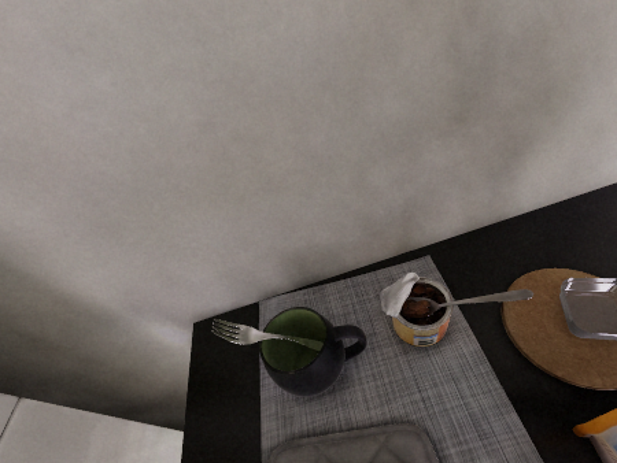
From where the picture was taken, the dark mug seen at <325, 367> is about 31 cm away.
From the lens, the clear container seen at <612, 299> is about 33 cm away.
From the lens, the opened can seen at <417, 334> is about 35 cm away.
